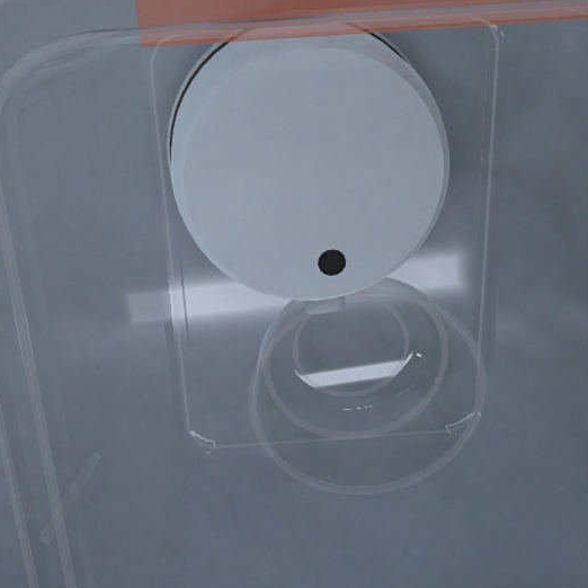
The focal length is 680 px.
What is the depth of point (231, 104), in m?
0.197
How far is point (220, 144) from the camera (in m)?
0.201
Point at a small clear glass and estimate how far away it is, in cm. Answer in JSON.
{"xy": [324, 374], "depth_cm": 27.4}
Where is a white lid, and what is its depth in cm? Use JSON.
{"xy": [274, 171], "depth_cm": 20.4}
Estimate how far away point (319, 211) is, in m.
0.208
